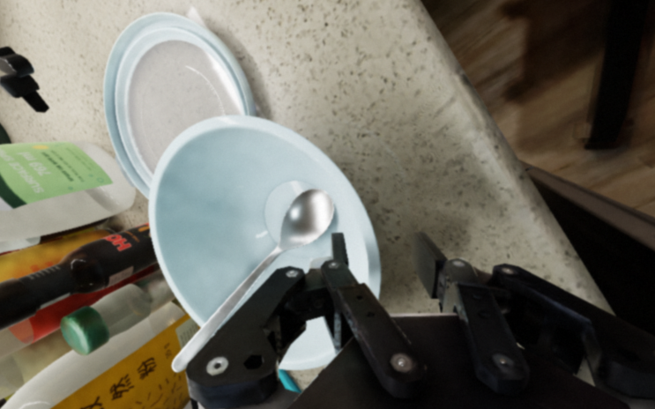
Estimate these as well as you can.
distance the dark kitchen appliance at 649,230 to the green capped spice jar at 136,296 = 54 centimeters
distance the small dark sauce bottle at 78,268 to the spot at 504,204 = 35 centimeters
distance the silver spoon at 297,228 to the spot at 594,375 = 20 centimeters
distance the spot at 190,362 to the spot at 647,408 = 12 centimeters
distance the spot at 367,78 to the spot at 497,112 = 89 centimeters
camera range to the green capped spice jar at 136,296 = 28 centimeters
